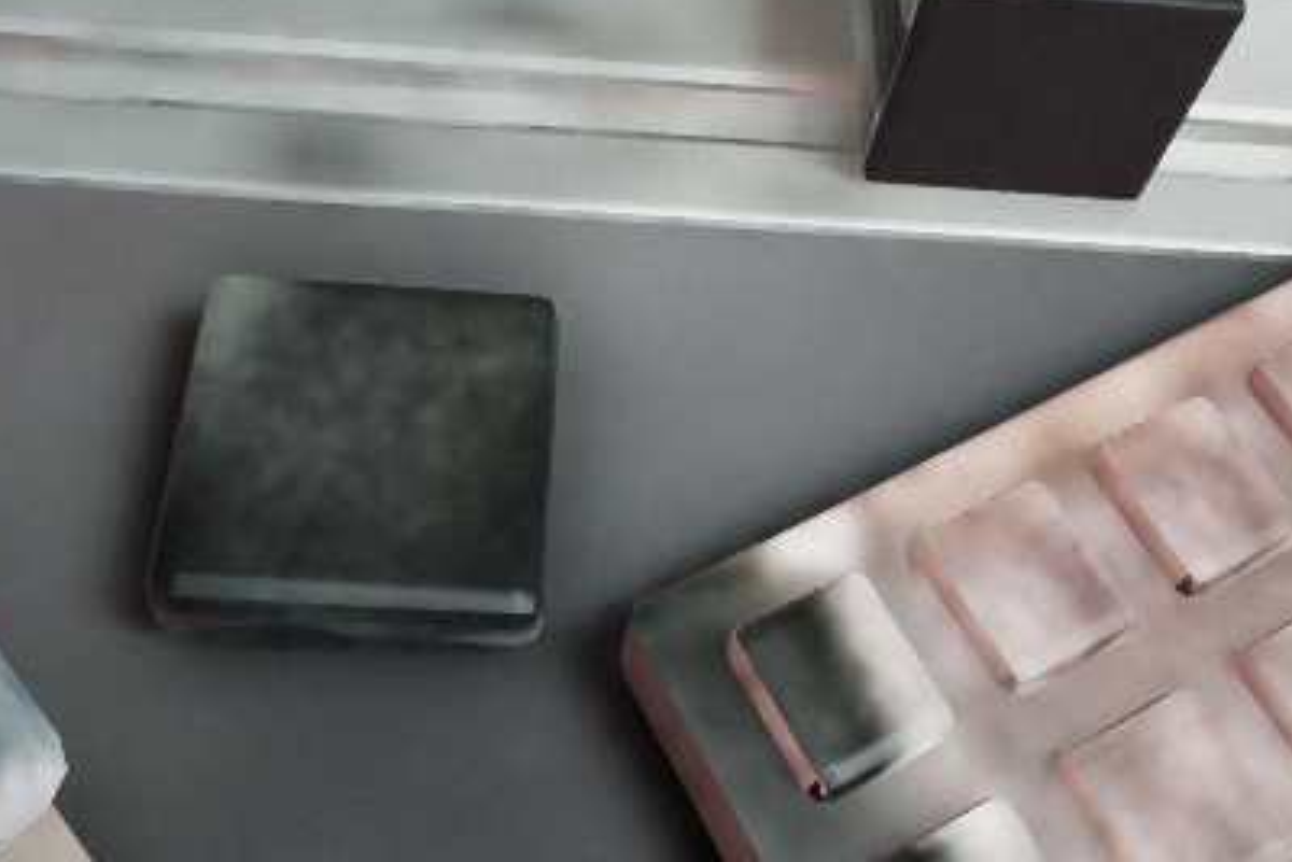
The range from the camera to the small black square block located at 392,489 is 14 cm.
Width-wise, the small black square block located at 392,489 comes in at 3 cm.
